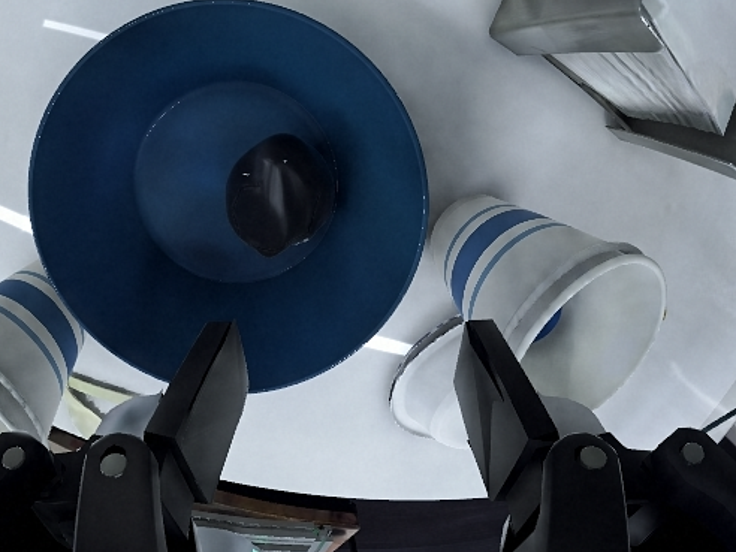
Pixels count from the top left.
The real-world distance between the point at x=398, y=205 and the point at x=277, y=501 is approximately 0.683 m.
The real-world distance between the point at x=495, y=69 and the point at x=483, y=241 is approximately 0.108 m.
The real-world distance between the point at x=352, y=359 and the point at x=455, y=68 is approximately 0.204 m.
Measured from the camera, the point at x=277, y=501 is 0.625 m away.
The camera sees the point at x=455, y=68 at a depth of 0.185 m.
